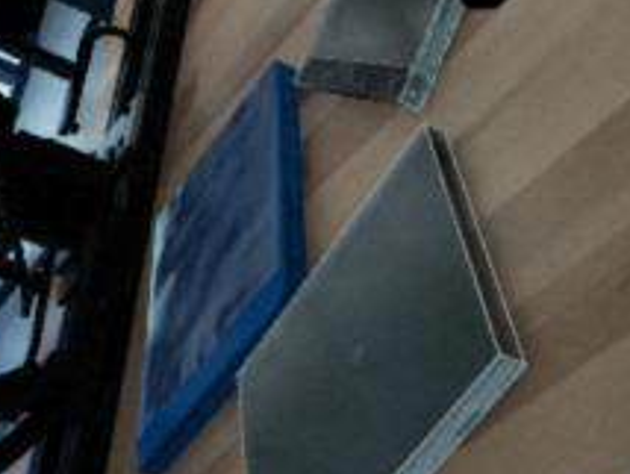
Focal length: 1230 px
Question: What is the depth value of the blue jewel case at (251,272)? Use cm.
Answer: 54.7 cm

Question: Camera-to-pixel (136,207) range? Use cm.
Answer: 76.3 cm

Question: Pixel (78,80) and the dark jewel case at (345,345): which of them is farther from the lens?
Answer: pixel (78,80)

Question: Roughly how far is the blue jewel case at (251,272) from the dark jewel case at (345,345) in the actual scene? Use cm.
Answer: 10.7 cm

